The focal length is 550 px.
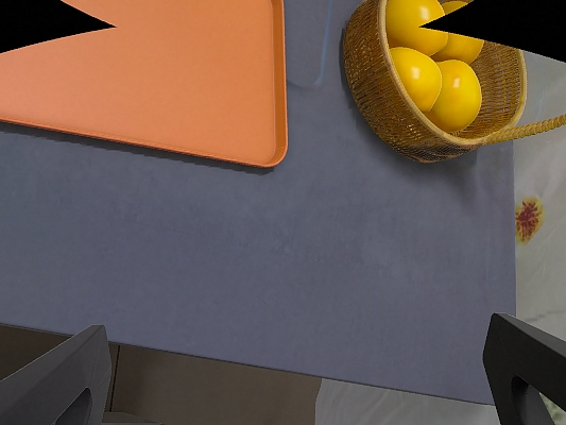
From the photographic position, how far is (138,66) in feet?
1.581

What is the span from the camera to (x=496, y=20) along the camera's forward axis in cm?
1.7

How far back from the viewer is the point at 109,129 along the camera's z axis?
455mm

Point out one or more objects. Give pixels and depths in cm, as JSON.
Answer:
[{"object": "wicker basket", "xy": [434, 142], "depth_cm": 61.0}]

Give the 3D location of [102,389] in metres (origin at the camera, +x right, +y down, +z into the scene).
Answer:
(-0.041, 0.040, 0.123)

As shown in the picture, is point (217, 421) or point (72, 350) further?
point (217, 421)

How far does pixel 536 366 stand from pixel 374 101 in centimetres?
52.4

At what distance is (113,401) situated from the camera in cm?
113.3

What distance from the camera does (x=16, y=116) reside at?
0.413 metres

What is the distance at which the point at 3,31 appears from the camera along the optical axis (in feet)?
0.053

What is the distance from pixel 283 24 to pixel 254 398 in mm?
996

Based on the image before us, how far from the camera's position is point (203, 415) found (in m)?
1.243

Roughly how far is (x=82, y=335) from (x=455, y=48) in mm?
641

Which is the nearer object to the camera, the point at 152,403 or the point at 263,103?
the point at 263,103

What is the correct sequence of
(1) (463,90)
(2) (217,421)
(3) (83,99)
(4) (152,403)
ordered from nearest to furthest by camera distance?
(3) (83,99), (1) (463,90), (4) (152,403), (2) (217,421)

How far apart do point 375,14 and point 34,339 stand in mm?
891

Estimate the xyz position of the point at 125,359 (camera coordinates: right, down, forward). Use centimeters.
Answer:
(-33.8, 31.6, 116.5)

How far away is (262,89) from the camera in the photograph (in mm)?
560
